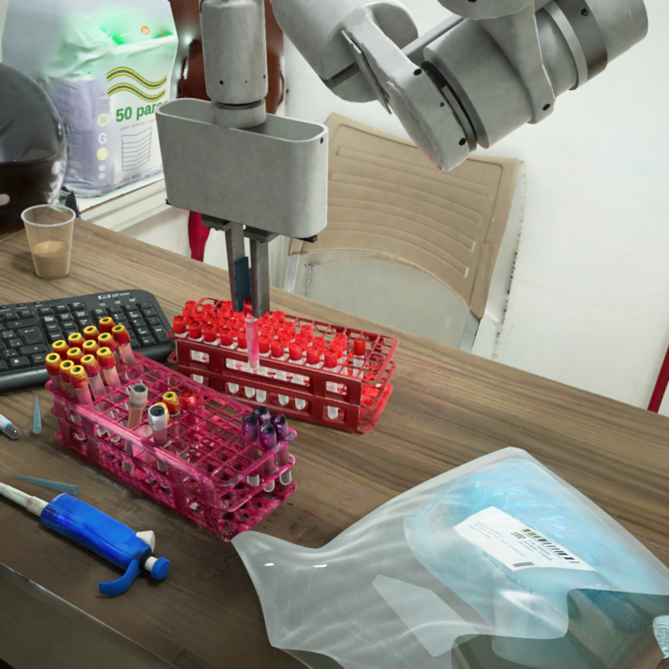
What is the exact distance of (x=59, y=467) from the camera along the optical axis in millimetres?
891

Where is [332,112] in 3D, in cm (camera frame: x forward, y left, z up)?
(186.9, 0.4, 46.7)

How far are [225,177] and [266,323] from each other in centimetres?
26.4

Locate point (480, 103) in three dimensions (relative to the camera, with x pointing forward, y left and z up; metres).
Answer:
(0.494, -0.081, 0.128)

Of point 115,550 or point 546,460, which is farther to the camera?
point 546,460

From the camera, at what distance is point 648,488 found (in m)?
0.931

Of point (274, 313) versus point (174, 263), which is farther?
point (174, 263)

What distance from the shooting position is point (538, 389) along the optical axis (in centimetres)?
108.3

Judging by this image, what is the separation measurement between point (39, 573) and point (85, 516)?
62 millimetres

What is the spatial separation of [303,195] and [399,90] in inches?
9.64

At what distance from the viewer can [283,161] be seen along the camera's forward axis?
0.726 m

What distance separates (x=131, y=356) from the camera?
937 millimetres

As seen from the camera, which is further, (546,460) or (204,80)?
(204,80)

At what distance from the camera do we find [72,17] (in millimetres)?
1420

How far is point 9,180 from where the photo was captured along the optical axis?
1.259 metres

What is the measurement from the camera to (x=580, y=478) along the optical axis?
938mm

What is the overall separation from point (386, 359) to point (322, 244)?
99.2 centimetres
